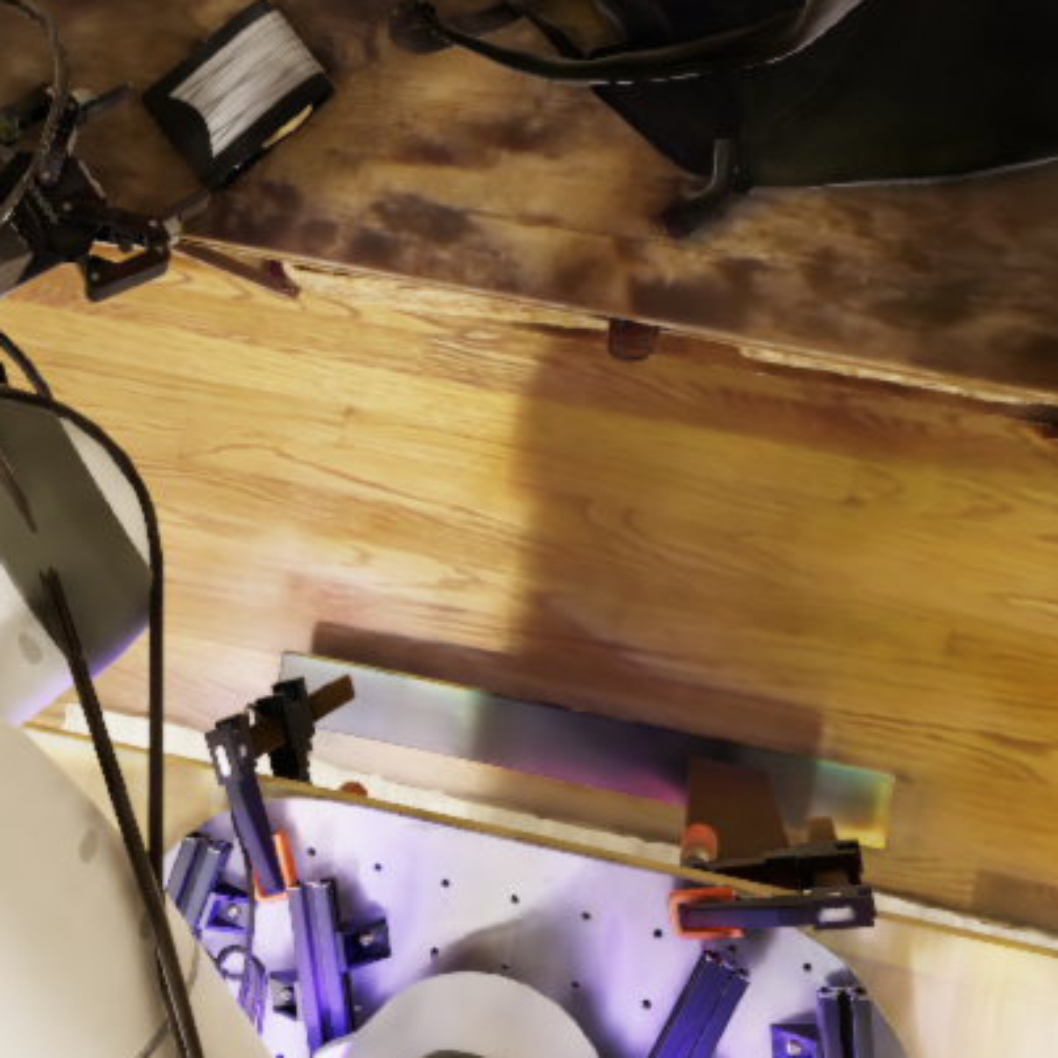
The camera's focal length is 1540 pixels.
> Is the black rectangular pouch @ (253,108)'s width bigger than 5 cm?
yes
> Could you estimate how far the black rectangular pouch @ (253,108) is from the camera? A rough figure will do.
105 cm
